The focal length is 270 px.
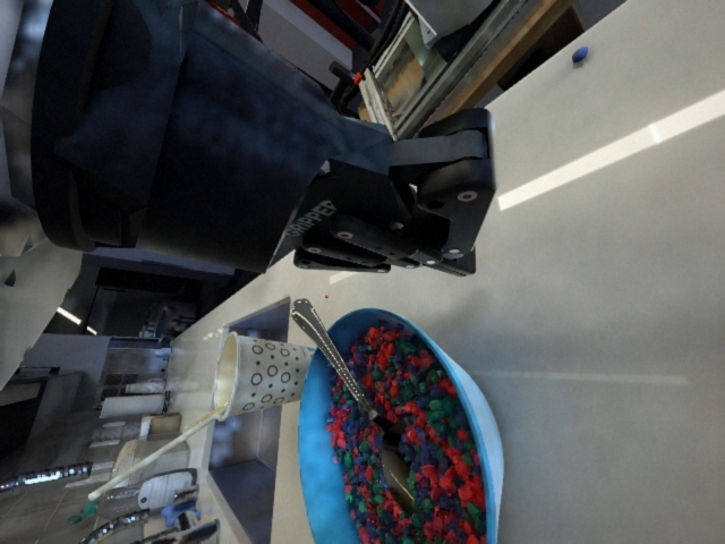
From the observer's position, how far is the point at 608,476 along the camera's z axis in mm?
129

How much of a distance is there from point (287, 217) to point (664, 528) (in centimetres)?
19.5

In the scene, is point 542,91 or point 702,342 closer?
point 702,342

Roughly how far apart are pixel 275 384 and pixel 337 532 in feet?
0.44

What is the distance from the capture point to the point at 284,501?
363 mm

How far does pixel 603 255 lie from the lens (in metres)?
0.15

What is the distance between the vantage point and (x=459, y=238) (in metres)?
0.11

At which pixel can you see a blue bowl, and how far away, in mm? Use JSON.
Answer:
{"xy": [314, 472], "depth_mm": 225}

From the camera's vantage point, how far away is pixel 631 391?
129 millimetres

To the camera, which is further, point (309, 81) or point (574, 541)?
point (574, 541)

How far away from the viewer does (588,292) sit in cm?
14.9

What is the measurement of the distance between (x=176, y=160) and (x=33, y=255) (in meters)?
0.06

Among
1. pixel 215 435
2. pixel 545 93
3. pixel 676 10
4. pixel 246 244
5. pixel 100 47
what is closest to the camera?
pixel 100 47

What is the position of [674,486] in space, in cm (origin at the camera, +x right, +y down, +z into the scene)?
(13.0, 9.0, 11.4)

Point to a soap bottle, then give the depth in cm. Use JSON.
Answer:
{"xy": [111, 507], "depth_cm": 66.4}

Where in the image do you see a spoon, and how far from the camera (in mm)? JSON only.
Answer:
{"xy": [394, 475], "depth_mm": 184}

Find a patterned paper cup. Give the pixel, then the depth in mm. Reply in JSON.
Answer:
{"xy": [245, 376], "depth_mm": 264}

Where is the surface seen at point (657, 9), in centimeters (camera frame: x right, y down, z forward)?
(16.1, -14.3, 14.9)

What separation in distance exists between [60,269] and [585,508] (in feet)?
0.82

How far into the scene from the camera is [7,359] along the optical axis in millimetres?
77

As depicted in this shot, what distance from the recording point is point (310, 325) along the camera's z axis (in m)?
0.23
